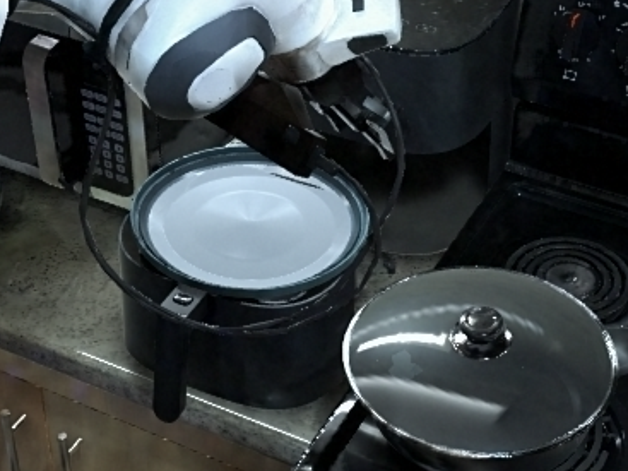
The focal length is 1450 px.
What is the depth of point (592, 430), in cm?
147.7
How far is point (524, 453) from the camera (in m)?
1.31
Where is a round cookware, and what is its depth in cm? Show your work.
Location: (527, 384)
Edge pixels: (344, 362), (617, 362)
Span in the image = 617 - 344 = 273 px
Actual span: about 26.4 cm
Depth = focal length * actual span / span in the image = 1450 * 26.4 / 273 = 140.2 cm
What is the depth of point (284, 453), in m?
1.51
